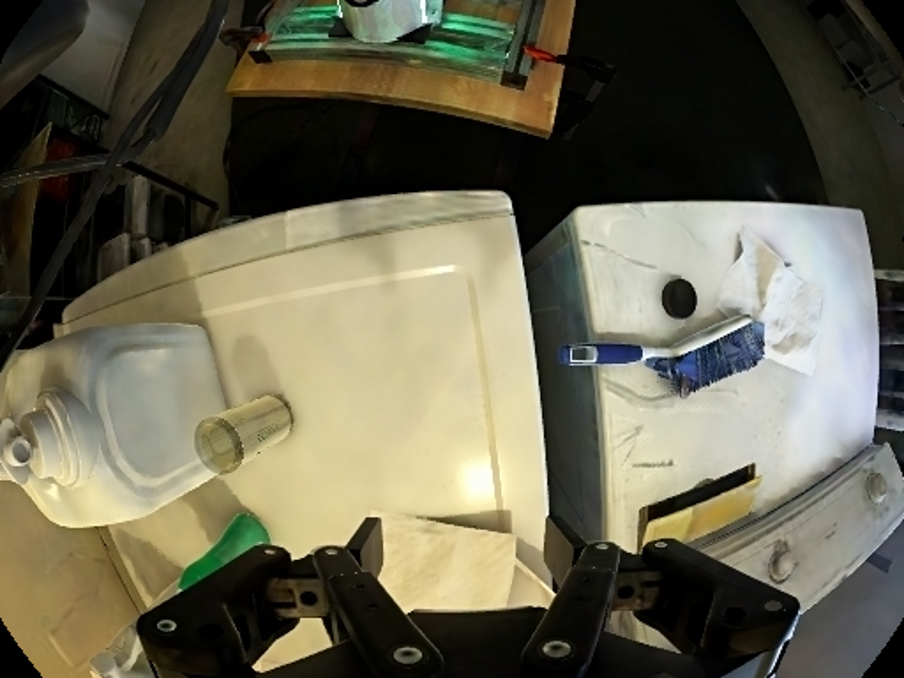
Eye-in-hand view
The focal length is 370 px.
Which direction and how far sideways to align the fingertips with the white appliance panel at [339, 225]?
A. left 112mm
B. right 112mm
A
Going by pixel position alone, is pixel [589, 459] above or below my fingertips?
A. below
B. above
B
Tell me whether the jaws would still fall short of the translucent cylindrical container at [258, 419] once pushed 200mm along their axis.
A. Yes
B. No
B
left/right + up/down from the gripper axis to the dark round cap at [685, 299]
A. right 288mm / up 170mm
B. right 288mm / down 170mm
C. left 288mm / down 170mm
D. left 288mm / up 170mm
A
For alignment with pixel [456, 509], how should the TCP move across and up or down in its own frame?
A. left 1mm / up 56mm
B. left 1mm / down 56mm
B
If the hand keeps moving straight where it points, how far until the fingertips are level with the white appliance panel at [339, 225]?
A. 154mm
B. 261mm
A
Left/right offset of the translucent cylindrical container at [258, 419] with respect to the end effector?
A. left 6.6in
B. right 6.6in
A
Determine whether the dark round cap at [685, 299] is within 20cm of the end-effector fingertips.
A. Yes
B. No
B
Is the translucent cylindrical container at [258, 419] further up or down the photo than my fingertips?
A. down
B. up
B
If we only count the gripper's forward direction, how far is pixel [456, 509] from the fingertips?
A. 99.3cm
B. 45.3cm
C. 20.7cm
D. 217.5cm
C
